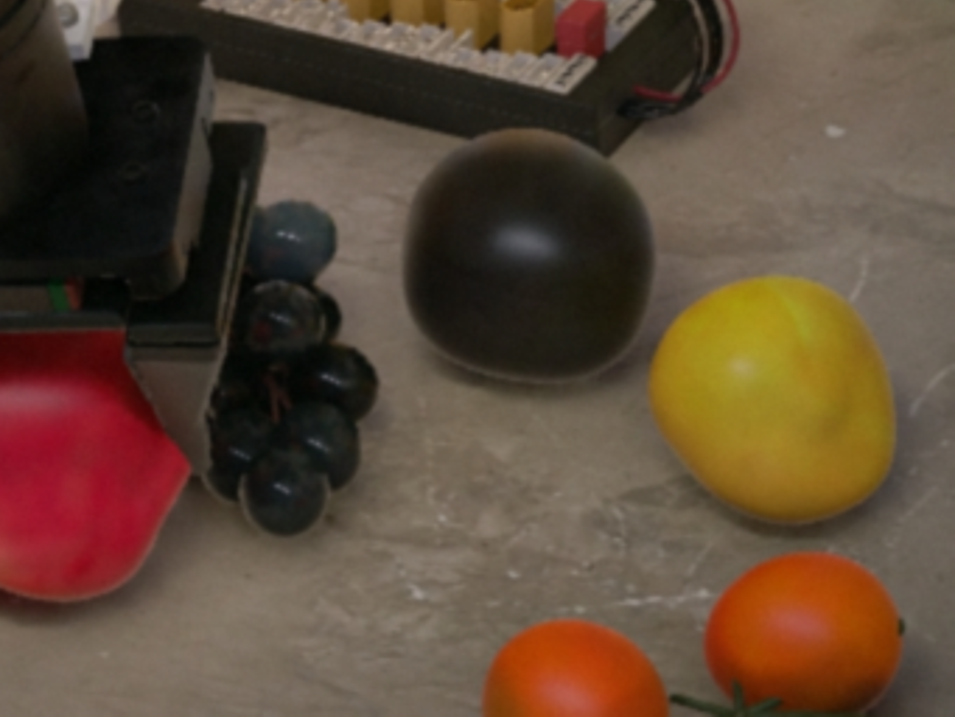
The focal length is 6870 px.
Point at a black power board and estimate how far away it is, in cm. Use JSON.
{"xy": [421, 40], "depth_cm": 172.9}
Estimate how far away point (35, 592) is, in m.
1.512
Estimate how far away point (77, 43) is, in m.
1.479
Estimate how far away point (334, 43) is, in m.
1.722
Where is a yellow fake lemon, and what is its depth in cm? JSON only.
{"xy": [799, 401], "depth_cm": 153.7}
